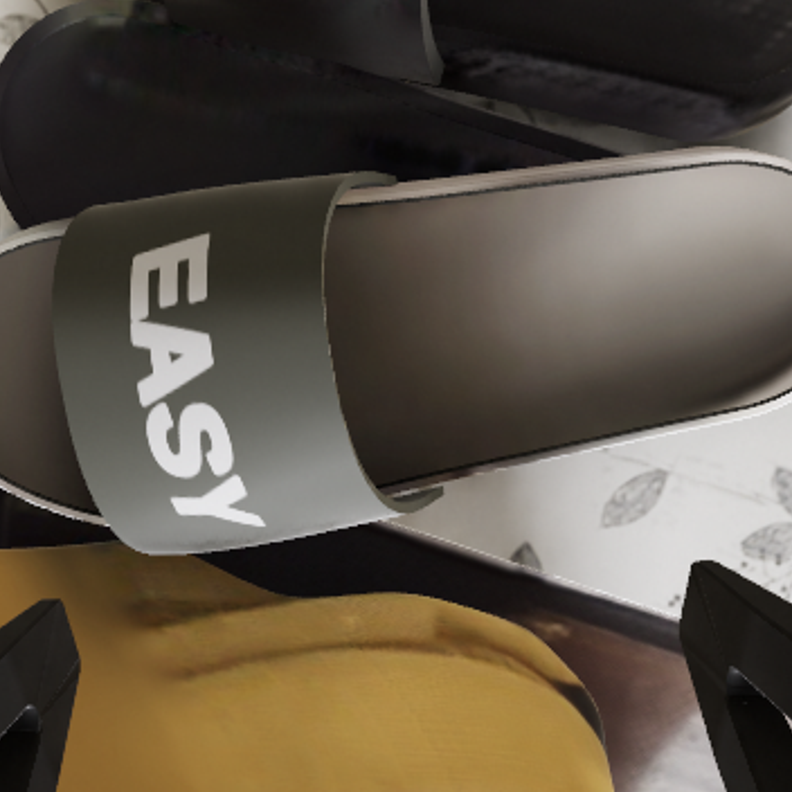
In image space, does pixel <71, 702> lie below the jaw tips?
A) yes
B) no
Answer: A) yes
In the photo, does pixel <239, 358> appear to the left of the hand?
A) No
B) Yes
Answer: B) Yes
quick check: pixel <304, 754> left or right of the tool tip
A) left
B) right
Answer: A) left
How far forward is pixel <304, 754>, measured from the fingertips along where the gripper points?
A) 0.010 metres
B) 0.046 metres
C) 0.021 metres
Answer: B) 0.046 metres
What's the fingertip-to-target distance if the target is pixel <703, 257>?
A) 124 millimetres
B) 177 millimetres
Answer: B) 177 millimetres
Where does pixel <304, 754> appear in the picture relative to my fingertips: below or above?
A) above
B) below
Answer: B) below
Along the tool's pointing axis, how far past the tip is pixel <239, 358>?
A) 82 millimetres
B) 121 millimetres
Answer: A) 82 millimetres
